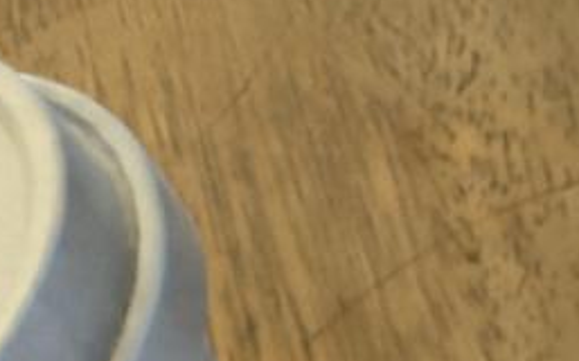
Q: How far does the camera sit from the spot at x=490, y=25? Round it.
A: Roughly 77 centimeters.
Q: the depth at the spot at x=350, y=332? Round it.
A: The depth is 74 centimeters.
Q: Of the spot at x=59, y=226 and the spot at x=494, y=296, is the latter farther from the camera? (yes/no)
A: Yes
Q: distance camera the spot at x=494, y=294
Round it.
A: Estimated at 73 centimeters.
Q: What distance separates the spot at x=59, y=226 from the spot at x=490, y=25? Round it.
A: Just about 24 centimeters.
